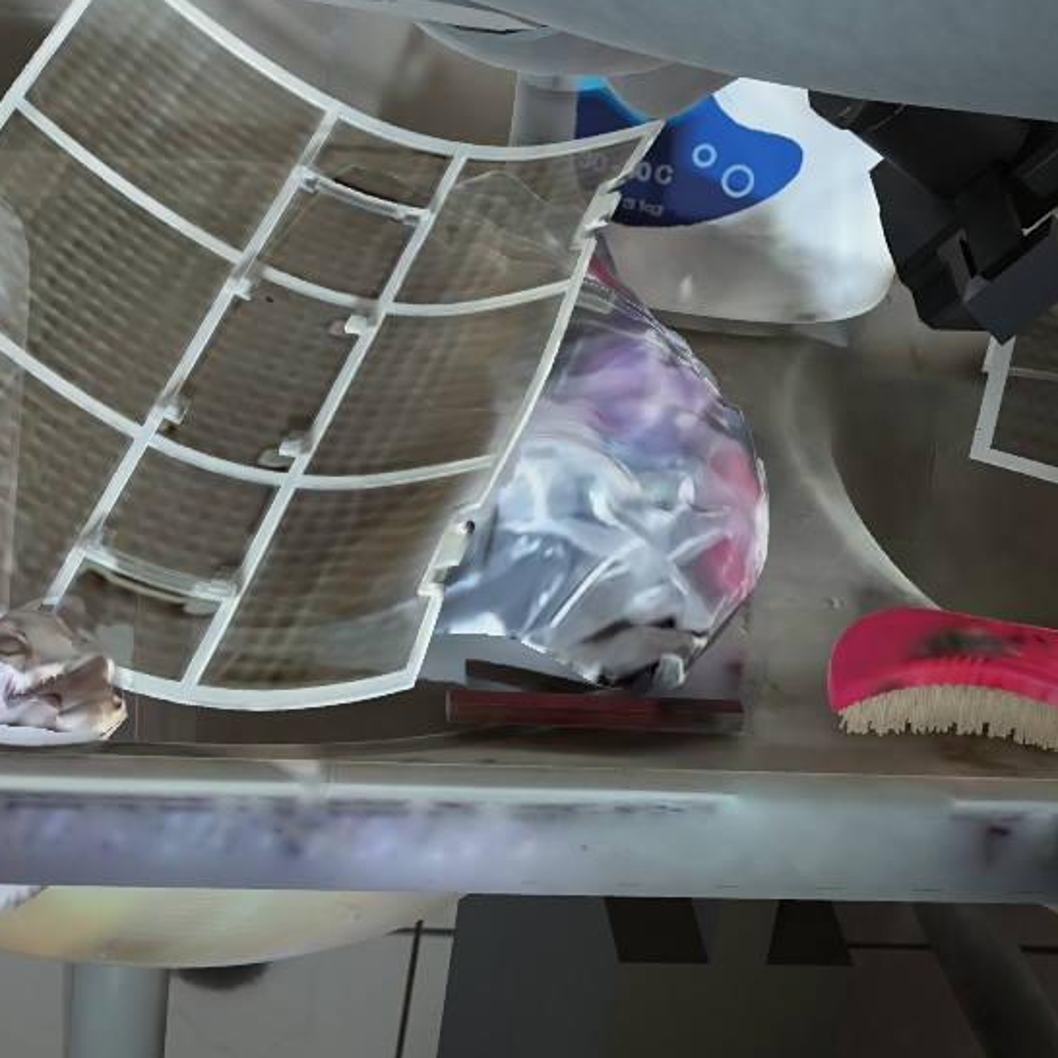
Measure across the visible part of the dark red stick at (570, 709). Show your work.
Physical size: about 10.4 cm
Endpoints: (445, 705), (744, 716)
Size in the image = sqrt((744 - 445)^2 + (716 - 705)^2) = 299 px
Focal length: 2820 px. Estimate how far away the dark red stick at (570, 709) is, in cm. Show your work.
Depth = focal length * physical size / size in the image = 2820 * 10.4 / 299 = 98.1 cm
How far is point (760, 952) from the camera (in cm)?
116.7
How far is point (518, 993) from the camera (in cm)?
139.1
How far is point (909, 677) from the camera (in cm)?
97.6
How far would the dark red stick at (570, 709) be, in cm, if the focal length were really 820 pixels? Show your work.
Depth = focal length * physical size / size in the image = 820 * 10.4 / 299 = 28.5 cm
